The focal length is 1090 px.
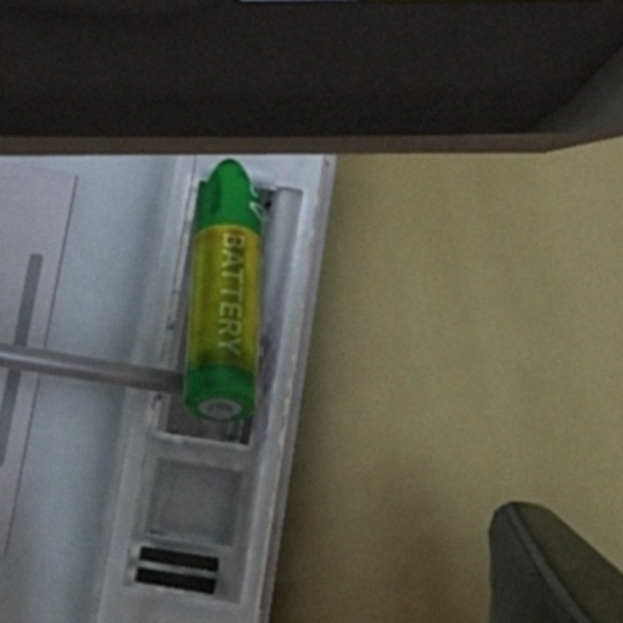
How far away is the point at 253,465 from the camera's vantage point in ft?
0.522

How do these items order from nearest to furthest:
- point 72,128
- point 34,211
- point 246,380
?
point 72,128, point 246,380, point 34,211

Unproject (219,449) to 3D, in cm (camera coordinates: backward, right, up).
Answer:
(-15.9, -1.3, -2.0)

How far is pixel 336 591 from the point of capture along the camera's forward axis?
0.572 ft

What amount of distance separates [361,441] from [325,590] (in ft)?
0.081

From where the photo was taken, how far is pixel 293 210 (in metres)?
0.166

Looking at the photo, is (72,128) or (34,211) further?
(34,211)

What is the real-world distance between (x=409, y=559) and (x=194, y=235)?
6.2 cm

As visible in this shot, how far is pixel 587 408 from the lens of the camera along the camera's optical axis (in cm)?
18.1

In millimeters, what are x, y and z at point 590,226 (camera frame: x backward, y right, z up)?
(-186, 47, 14)

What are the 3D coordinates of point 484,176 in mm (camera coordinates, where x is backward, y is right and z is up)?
(-187, 29, 23)

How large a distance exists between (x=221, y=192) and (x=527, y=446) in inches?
2.56

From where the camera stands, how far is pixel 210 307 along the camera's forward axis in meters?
0.155

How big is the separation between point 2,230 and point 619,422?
0.342ft

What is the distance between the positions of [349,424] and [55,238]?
0.184 feet

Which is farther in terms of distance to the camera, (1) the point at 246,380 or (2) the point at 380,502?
(2) the point at 380,502

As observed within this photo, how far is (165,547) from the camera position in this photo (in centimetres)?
15.7

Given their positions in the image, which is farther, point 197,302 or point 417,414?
point 417,414

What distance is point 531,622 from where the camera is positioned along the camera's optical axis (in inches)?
3.75

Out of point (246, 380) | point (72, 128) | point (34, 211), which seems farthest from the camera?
point (34, 211)

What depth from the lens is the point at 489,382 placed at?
18.1 cm

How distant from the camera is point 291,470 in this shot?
178 mm

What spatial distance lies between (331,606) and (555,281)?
0.065 m
